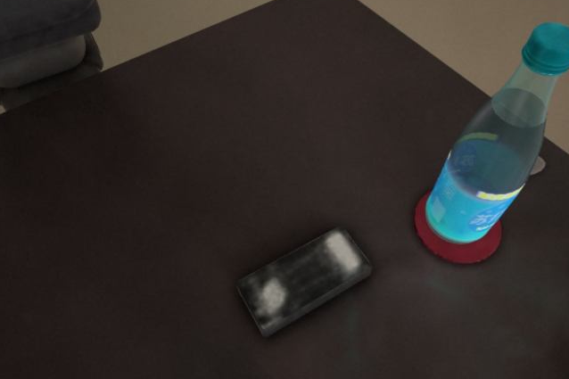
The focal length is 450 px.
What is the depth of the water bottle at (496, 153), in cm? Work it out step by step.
True size ≈ 6.2 cm
Opposite edges: (459, 135), (531, 171)
Size in the image = sqrt((531 - 459)^2 + (171 - 135)^2) = 80 px
Depth = focal length * true size / size in the image = 450 * 6.2 / 80 = 34.9 cm
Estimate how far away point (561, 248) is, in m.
0.460
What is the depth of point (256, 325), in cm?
40.1
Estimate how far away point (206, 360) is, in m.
0.383
